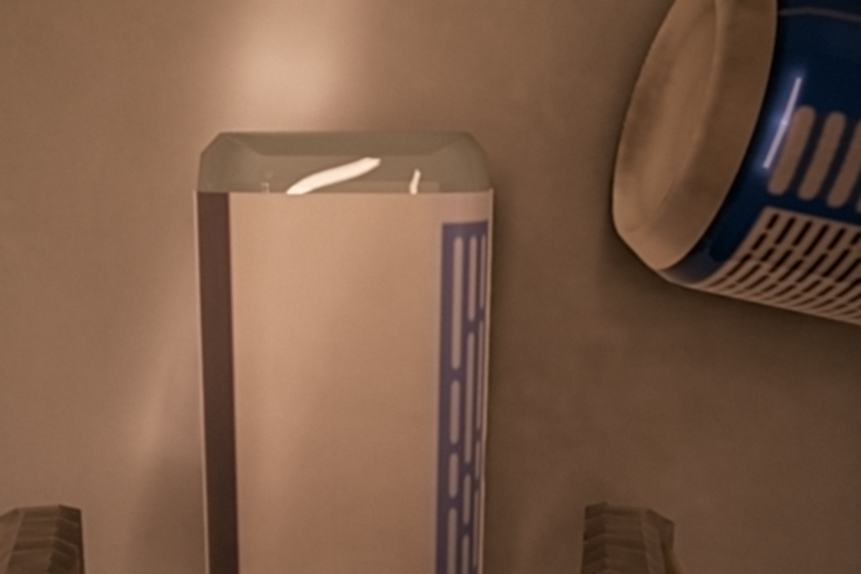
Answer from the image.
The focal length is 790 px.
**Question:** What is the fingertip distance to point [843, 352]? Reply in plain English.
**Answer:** Point [843, 352] is located 13.4 cm from the end effector's fingertips.

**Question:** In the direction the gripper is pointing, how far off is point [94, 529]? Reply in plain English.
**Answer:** To be level with point [94, 529], the gripper must still advance 4.6 cm.

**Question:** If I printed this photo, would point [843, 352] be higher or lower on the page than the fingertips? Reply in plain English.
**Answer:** In the photo, point [843, 352] appears higher than the fingertips.

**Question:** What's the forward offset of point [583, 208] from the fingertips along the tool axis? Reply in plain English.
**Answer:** The gripper's remaining advance to be level with point [583, 208] is 3.6 cm.

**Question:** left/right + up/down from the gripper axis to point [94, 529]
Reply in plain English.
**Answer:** Aligning the claw with point [94, 529] in the end effector's frame takes 6.8 cm to the left and 2.1 cm down.

